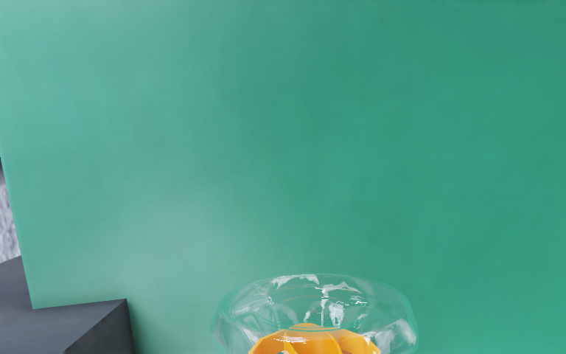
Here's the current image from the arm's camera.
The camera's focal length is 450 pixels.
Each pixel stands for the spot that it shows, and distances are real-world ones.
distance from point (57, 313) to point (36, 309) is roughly 1.7 centimeters
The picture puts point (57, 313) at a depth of 17.6 centimeters.
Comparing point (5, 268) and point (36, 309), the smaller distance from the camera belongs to point (36, 309).
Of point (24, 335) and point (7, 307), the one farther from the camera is point (7, 307).
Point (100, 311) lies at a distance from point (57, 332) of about 1.9 centimeters.
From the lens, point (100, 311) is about 17.2 centimeters away.
